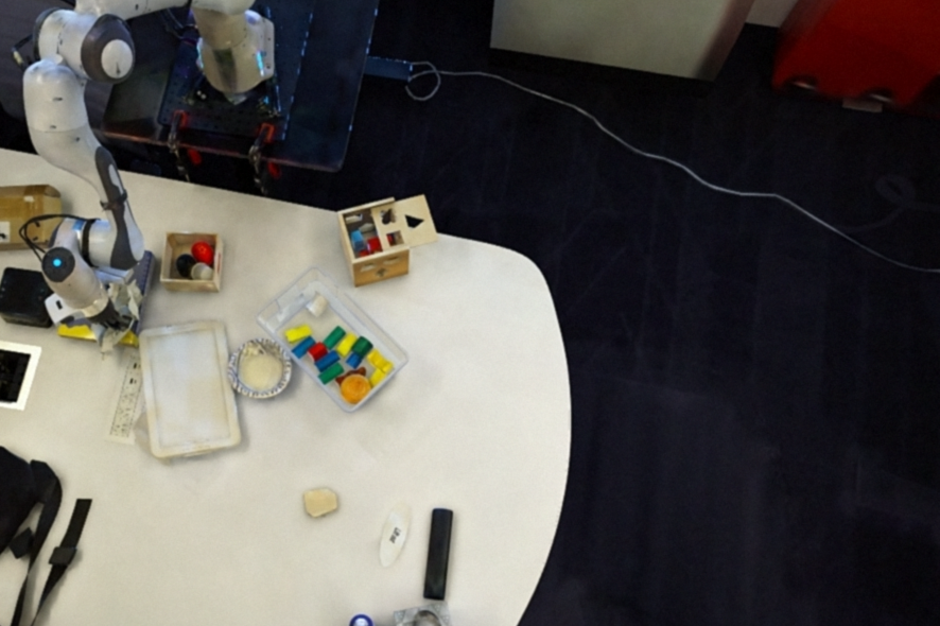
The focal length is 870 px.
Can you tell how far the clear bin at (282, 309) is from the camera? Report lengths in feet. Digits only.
6.8
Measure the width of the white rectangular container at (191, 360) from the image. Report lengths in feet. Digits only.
0.7
